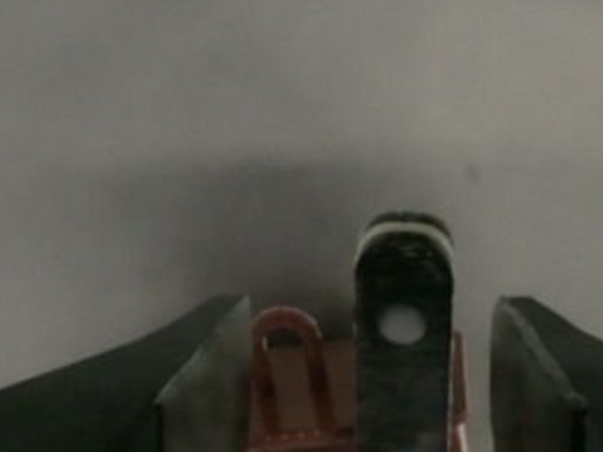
From where the picture was taken, the surface at (128, 451) is about 12.3 cm away.
From the viewpoint of this photo, the surface at (390, 205) is 21.8 cm away.
Of the surface at (485, 290) and the surface at (192, 383), the more remote from the camera is the surface at (485, 290).
Going straight from the surface at (390, 205) to the surface at (192, 383) covers 7.6 cm.
The surface at (203, 186) lies at roughly 21.8 cm from the camera.
